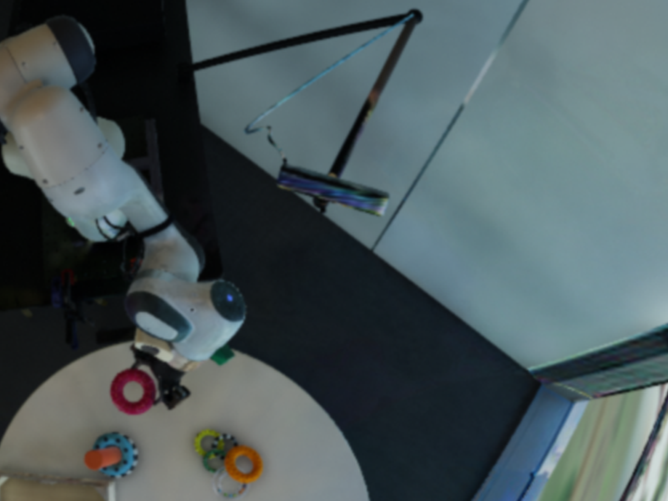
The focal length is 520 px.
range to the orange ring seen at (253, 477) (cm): 104.5
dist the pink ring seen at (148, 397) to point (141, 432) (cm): 20.2
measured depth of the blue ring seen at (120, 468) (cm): 99.4
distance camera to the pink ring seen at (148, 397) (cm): 93.7
